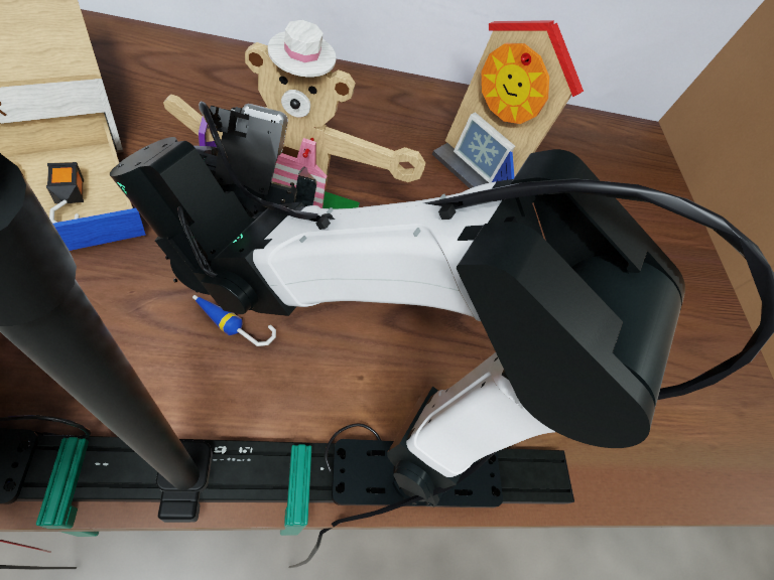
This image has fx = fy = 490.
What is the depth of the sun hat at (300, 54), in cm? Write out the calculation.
True size ≈ 5.6 cm
Edge pixels: (283, 70), (323, 34)
Size in pixels = √((323 - 283)² + (70 - 34)²) = 54 px
Distance = focal length × true size / size in pixels = 490 × 5.6 / 54 = 50.8 cm
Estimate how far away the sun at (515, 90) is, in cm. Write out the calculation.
True size ≈ 11.1 cm
Edge pixels: (515, 43), (515, 122)
Size in pixels = 122 - 43 = 79 px
Distance = focal length × true size / size in pixels = 490 × 11.1 / 79 = 68.8 cm
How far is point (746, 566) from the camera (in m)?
1.407
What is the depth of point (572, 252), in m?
0.275
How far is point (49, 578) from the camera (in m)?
1.039
